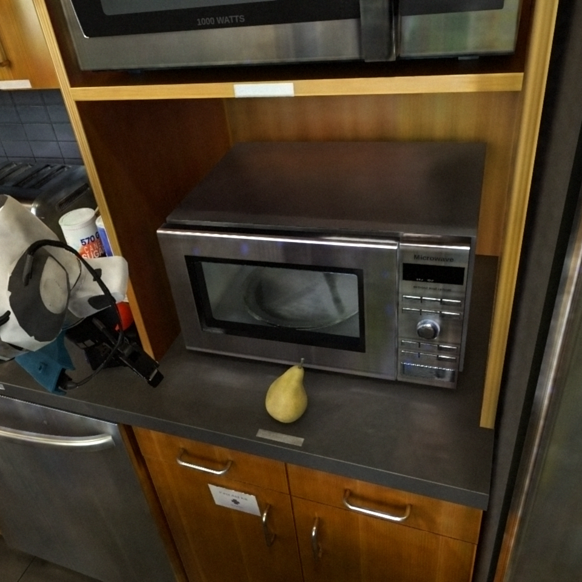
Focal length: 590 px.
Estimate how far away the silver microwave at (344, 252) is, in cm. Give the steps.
Actual size ≈ 48.2 cm
Edges: (157, 232), (473, 266)
Apparent size = √((473 − 157)² + (266 − 232)²) = 318 px
Distance = focal length × actual size ÷ apparent size = 590 × 48.2 ÷ 318 = 89.4 cm
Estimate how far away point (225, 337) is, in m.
1.048
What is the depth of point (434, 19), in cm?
58.5
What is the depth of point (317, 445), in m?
0.898
